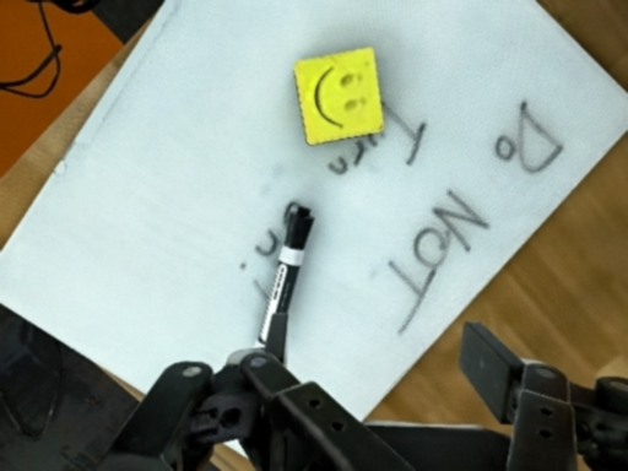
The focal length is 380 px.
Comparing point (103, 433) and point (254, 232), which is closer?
point (254, 232)

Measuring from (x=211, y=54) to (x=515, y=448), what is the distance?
26.0cm

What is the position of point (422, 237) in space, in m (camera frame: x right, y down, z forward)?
(0.081, 0.001, 0.279)

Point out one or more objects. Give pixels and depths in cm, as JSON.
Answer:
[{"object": "yellow smiley face block", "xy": [340, 84], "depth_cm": 23.5}]

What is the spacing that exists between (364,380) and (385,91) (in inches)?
8.67

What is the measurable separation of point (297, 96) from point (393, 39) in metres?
0.073

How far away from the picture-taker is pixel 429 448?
85mm

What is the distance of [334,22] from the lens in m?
0.247

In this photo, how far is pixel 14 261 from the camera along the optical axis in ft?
0.896

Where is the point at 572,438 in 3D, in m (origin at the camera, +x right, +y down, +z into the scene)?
(0.056, 0.044, 0.081)

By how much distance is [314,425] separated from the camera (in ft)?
0.266

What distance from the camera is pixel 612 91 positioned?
0.262 meters

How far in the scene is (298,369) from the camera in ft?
0.979

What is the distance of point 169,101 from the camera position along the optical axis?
0.832 feet

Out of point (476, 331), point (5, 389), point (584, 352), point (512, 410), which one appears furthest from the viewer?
point (5, 389)

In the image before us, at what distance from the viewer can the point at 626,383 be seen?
0.364 feet

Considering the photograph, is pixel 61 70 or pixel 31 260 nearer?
pixel 31 260

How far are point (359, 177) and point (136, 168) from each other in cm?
15.6
